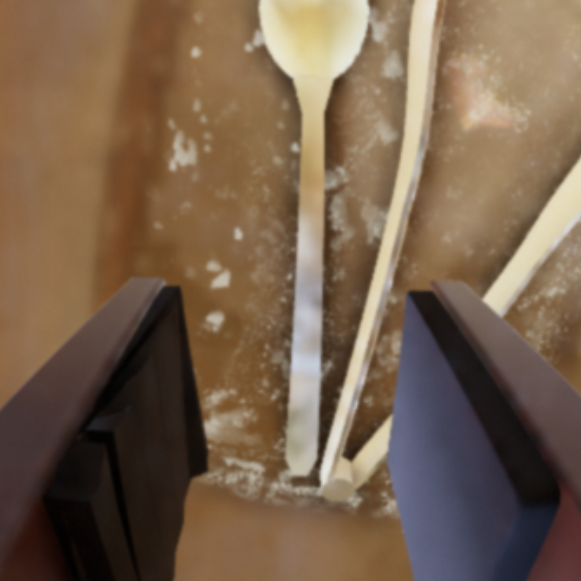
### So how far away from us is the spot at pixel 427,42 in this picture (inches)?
approximately 6.0 inches

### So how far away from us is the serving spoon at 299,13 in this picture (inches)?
approximately 7.0 inches

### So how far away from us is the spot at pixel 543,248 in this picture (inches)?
approximately 7.3 inches

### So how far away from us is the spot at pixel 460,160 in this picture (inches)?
approximately 7.9 inches

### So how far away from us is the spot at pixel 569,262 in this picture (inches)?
approximately 8.4 inches

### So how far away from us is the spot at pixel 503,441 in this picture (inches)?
approximately 1.3 inches

